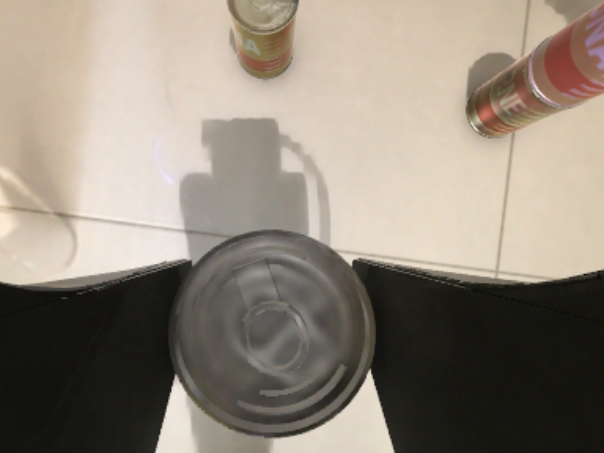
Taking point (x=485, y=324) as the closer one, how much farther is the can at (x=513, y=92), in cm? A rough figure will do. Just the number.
24
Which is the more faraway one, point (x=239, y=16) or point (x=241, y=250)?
point (x=239, y=16)
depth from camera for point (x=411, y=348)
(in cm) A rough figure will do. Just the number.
7
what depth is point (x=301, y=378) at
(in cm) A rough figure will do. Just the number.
9
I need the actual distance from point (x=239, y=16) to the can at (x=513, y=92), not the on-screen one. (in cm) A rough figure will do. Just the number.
22
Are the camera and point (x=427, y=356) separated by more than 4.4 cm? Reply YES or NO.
YES
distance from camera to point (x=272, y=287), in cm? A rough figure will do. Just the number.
9
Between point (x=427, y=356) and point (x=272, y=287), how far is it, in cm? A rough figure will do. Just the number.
4
